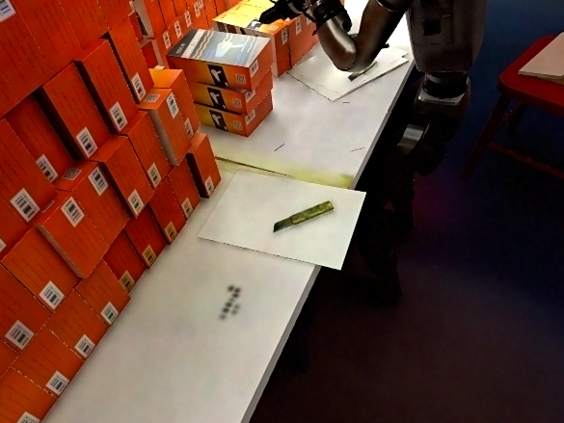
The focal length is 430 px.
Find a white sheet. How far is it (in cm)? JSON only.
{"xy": [275, 201], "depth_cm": 78.4}
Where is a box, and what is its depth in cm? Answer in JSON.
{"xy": [3, 42], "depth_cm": 43.3}
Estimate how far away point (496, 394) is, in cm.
123.4
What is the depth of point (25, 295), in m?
0.500
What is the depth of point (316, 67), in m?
1.079
